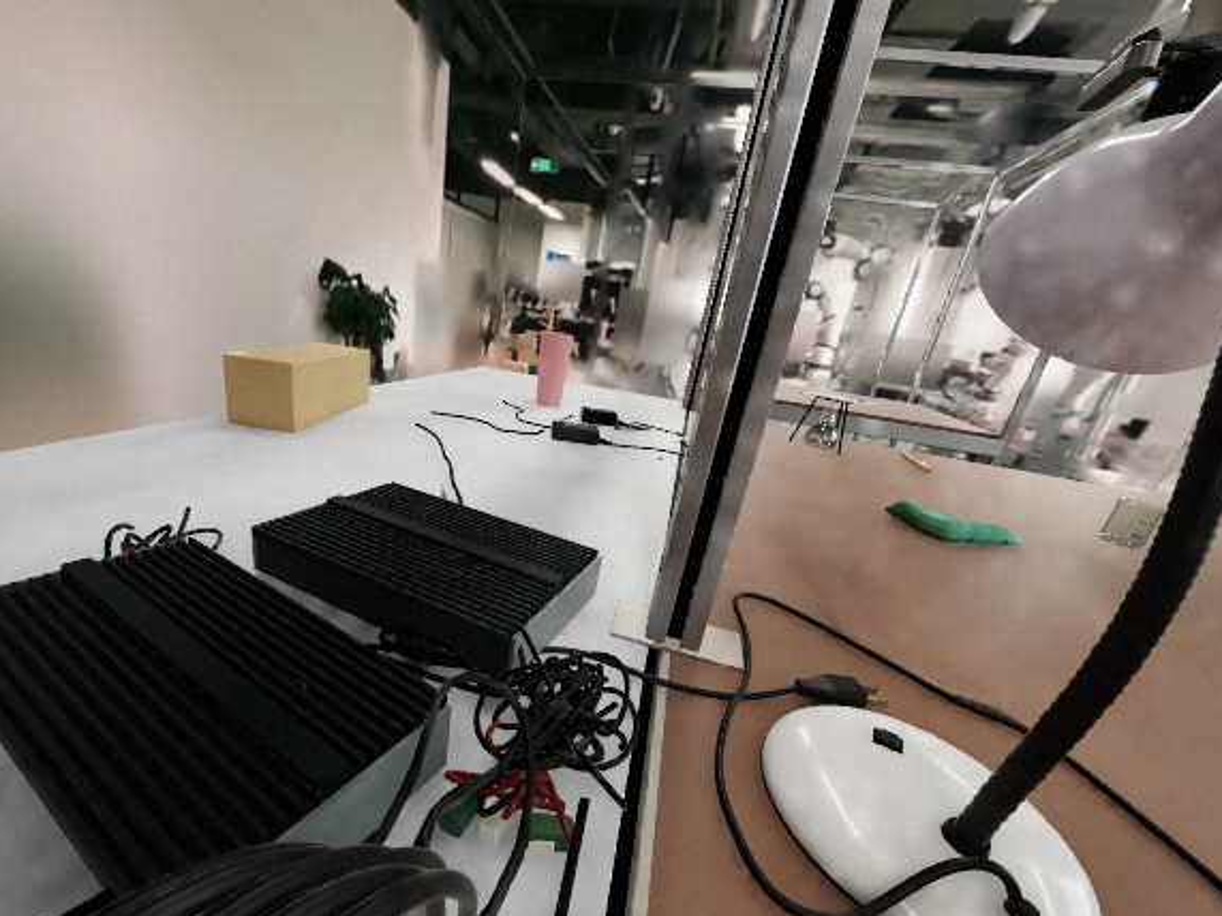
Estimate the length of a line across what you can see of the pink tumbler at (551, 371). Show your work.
Physical size ≈ 16.3 cm
Opposite edges: (546, 406), (558, 334)
Size in the image = sqrt((558 - 546)^2 + (406 - 334)^2) = 73 px
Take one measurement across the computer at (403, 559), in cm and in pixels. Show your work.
Physical size ≈ 23.7 cm
Opposite edges: (278, 517), (573, 616)
Size in the image = sqrt((573 - 278)^2 + (616 - 517)^2) = 311 px
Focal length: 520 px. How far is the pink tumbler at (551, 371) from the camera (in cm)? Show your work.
Distance = focal length * physical size / size in the image = 520 * 16.3 / 73 = 116.1 cm
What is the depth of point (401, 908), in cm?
12.4
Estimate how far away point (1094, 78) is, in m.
0.655
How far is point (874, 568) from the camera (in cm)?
58.6
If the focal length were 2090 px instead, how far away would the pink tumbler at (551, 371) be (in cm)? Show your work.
Distance = focal length * physical size / size in the image = 2090 * 16.3 / 73 = 466.7 cm
